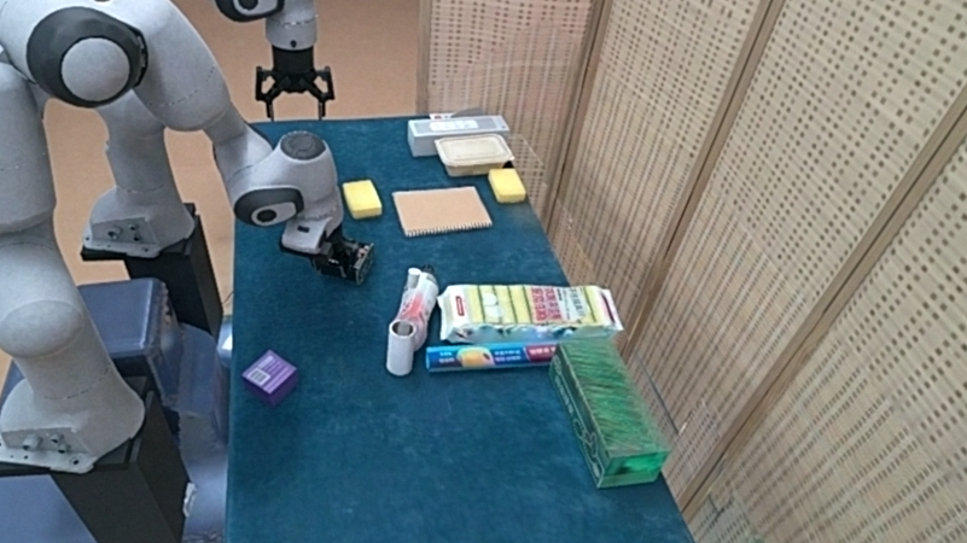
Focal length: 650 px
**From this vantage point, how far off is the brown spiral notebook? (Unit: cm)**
About 153cm

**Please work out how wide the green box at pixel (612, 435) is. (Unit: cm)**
About 13cm

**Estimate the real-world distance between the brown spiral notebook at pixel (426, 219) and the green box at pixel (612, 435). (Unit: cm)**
About 70cm

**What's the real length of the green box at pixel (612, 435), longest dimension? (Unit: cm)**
About 26cm

